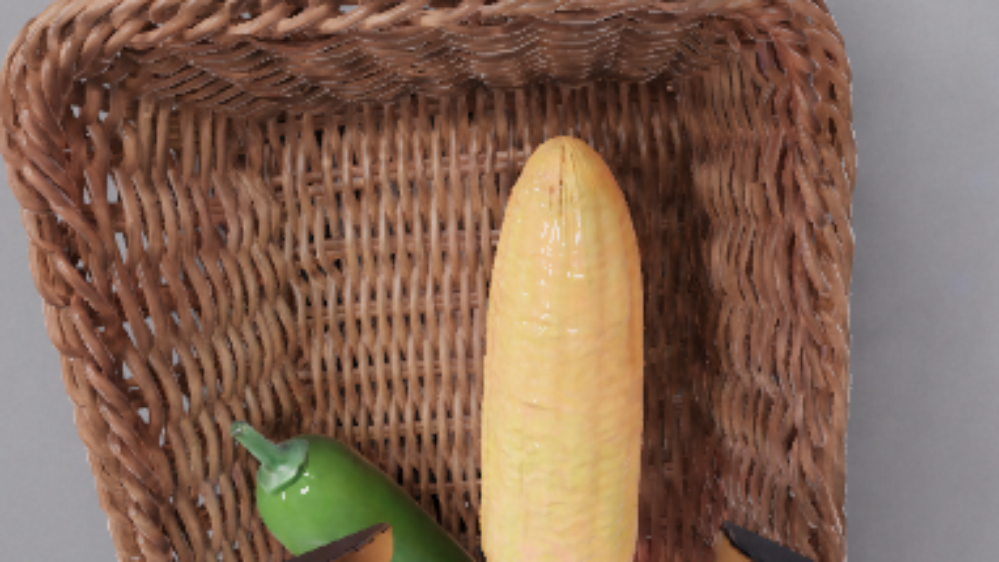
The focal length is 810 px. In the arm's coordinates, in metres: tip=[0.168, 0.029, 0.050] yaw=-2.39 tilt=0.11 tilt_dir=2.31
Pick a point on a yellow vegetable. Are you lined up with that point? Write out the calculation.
Yellow vegetable: at (547, 273)
Going straight down, the gripper lands at: (558, 426)
Error right in the picture ~ -0.003 m
Error up in the picture ~ 0.040 m
Picture right, in the arm's axes = (cos(yaw), sin(yaw)) = (cos(-2.39), sin(-2.39)) = (-0.731, -0.683)
Picture up, in the arm's axes = (-sin(yaw), cos(yaw)) = (0.683, -0.731)
Move = error right * picture right + error up * picture up = -0.003 * (-0.731, -0.683) + 0.040 * (0.683, -0.731) = (0.030, -0.027) m
Goal = tip + move = (0.168, 0.029) + (0.030, -0.027) = (0.198, 0.002) m
Distance to move = sqrt(0.030**2 + (-0.027)**2) = 0.040 m
Lined up (within 0.02 m)? 0.040 >= 0.02, so no
